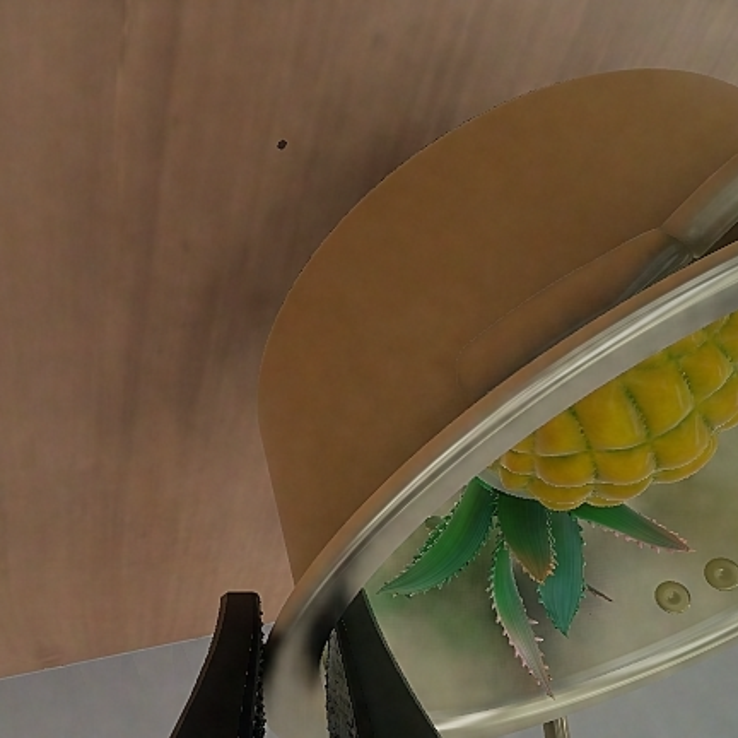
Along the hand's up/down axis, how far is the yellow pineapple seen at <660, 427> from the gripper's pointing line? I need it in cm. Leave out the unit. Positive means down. -4.1
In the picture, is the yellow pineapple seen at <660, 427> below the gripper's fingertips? no
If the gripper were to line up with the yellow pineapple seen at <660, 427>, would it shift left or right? right
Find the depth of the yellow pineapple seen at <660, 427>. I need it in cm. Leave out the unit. 11.7
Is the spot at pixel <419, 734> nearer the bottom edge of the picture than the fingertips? yes
